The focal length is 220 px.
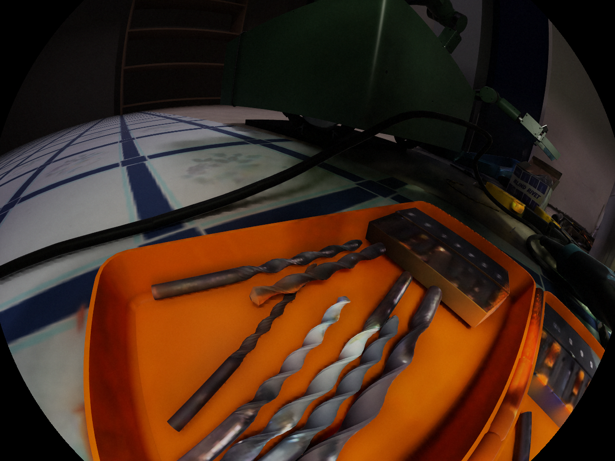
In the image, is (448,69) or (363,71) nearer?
(363,71)

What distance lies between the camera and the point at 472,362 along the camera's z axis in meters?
0.063

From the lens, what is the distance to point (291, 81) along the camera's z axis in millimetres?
283

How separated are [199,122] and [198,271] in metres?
0.679

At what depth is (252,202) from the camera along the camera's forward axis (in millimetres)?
158

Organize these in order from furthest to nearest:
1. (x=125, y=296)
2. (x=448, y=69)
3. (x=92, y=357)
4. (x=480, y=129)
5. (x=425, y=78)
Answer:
(x=448, y=69) > (x=425, y=78) > (x=480, y=129) > (x=125, y=296) > (x=92, y=357)

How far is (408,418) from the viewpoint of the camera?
47 millimetres

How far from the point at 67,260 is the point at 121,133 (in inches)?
23.07

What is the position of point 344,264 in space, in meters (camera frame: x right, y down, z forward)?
(0.016, 0.015, 0.096)

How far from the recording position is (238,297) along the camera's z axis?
82 mm

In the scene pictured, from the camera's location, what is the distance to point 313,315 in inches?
3.16

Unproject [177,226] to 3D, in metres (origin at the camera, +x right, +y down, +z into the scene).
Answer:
(-0.079, -0.002, 0.119)

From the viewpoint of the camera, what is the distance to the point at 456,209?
226mm

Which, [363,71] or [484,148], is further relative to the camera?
[484,148]

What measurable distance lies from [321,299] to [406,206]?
0.089 meters

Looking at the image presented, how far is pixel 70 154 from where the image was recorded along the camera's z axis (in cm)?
25.0

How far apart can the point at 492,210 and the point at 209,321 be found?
0.401 meters
